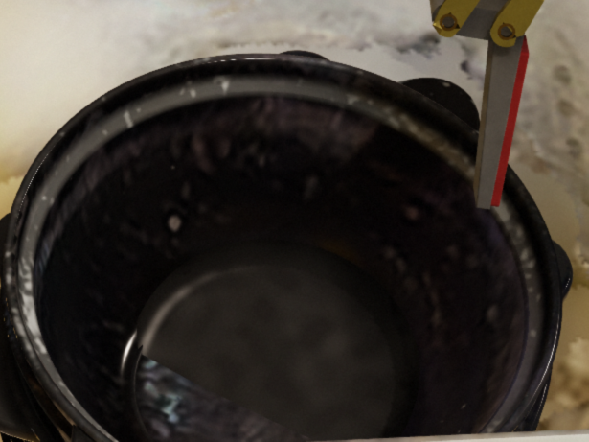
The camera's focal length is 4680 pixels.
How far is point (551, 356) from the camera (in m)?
1.618
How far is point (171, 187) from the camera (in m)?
1.710
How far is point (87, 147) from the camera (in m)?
1.673
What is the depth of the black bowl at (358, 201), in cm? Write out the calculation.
Actual span ≈ 19.4 cm
Edges: (4, 247), (553, 247)
Apparent span = 553 − 4 = 549 px
Depth = focal length × actual span / apparent span = 4680 × 19.4 / 549 = 165.4 cm
